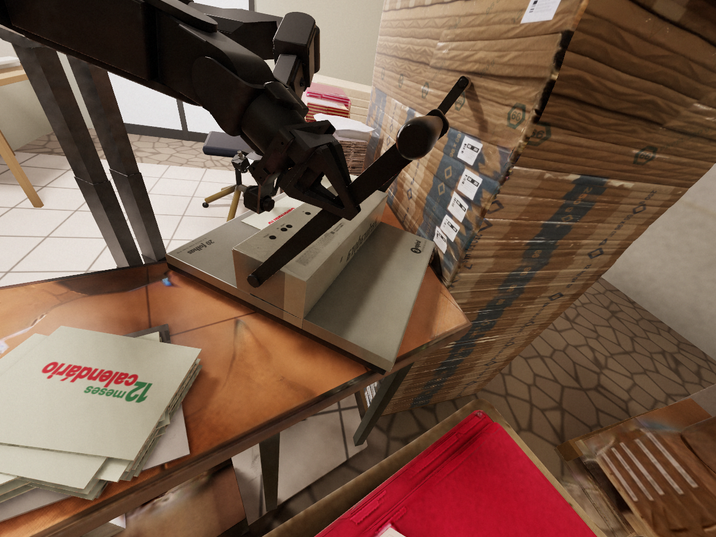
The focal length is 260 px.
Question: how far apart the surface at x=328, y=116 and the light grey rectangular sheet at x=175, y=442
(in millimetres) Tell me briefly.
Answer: Straight line: 1189 millimetres.

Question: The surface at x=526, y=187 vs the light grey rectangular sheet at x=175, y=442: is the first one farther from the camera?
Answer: yes

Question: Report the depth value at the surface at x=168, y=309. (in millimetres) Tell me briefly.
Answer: Somewhere near 480 millimetres.

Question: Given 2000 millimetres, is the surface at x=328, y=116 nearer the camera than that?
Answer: yes

